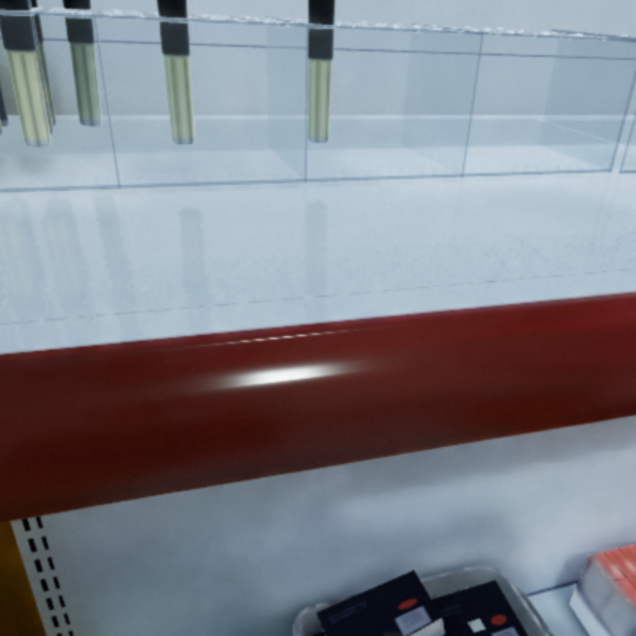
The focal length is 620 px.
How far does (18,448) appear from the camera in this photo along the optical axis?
4.82 inches

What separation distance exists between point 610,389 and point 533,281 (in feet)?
0.116

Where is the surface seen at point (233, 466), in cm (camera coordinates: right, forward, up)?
(-1.9, 13.5, -3.4)

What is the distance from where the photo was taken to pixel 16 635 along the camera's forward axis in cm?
65.2

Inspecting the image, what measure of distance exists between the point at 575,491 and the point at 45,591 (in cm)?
54.2

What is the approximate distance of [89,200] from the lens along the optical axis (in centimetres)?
22.3

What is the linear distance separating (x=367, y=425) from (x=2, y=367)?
3.02 inches

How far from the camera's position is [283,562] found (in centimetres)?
57.7

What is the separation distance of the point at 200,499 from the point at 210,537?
0.153 feet

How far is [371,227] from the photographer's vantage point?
20.6cm

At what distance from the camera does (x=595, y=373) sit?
0.156 m

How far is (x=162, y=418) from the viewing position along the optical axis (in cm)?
12.9

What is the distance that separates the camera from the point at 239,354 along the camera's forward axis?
0.442 ft

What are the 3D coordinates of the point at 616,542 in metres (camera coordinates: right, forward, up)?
(0.377, 0.732, -0.284)

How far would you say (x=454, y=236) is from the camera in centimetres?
20.1

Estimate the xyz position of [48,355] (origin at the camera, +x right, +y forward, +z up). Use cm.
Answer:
(-5.3, 12.6, -0.8)

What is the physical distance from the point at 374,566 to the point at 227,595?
0.503ft
